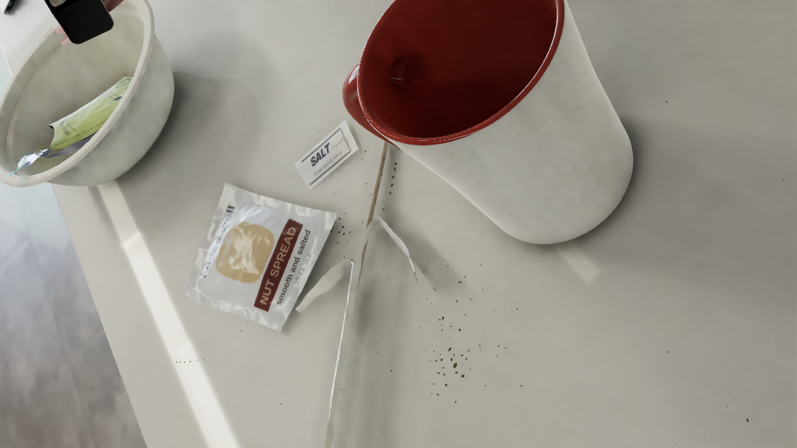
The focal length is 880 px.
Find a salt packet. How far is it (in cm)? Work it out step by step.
Position in the image: (344, 145)
Edge pixels: (301, 177), (351, 134)
Span in the image = sqrt((351 - 301)^2 + (177 - 134)^2) = 66 px
Actual span ≈ 3.9 cm
Depth = focal length * actual span / span in the image = 880 * 3.9 / 66 = 52.0 cm
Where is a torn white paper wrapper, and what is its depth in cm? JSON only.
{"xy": [320, 289], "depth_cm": 44.4}
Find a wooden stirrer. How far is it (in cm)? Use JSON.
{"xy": [373, 197], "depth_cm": 46.3}
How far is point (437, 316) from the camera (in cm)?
41.9
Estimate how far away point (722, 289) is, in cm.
35.3
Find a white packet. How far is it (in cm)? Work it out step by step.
Position in the image: (272, 241)
Edge pixels: (237, 314), (279, 200)
Span in the image = sqrt((279 - 237)^2 + (314 - 200)^2) = 121 px
Actual span ≈ 6.9 cm
Depth = focal length * actual span / span in the image = 880 * 6.9 / 121 = 50.2 cm
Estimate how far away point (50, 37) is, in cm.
63.7
